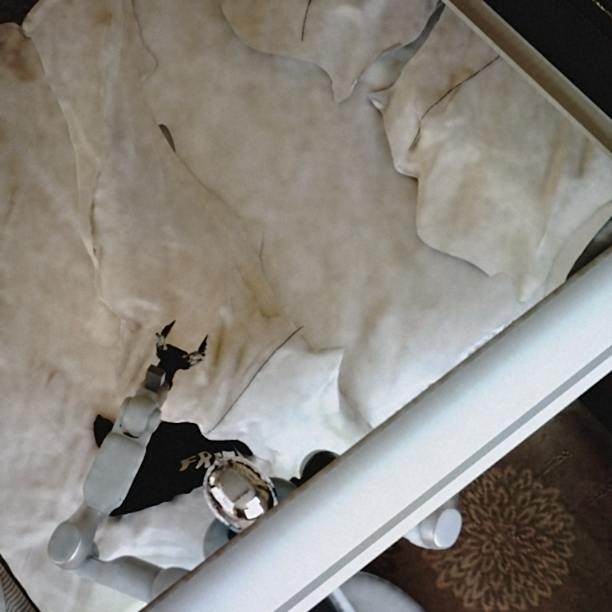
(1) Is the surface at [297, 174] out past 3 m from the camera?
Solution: yep
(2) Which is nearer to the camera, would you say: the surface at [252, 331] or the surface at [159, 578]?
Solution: surface at [159, 578]
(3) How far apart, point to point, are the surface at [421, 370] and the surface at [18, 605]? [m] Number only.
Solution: 1.27
